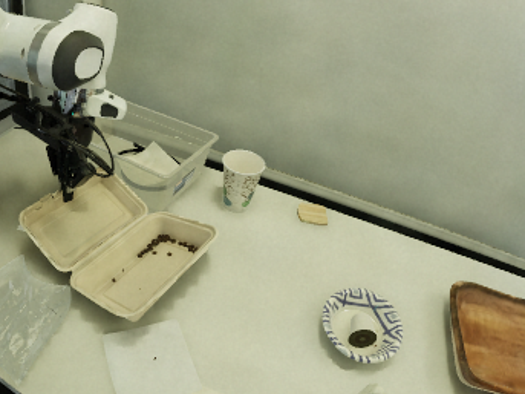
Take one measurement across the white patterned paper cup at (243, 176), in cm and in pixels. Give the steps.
Physical size ≈ 13.0 cm
Edge pixels: (243, 150), (243, 211)
Apparent size = 211 - 150 = 61 px
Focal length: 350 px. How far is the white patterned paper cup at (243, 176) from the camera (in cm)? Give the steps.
Distance = focal length · physical size / apparent size = 350 · 13.0 / 61 = 74.6 cm
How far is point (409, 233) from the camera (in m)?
0.981
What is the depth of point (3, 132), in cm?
86.9
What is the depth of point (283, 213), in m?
0.785
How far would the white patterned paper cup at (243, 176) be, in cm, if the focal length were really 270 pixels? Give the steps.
Distance = focal length · physical size / apparent size = 270 · 13.0 / 61 = 57.5 cm
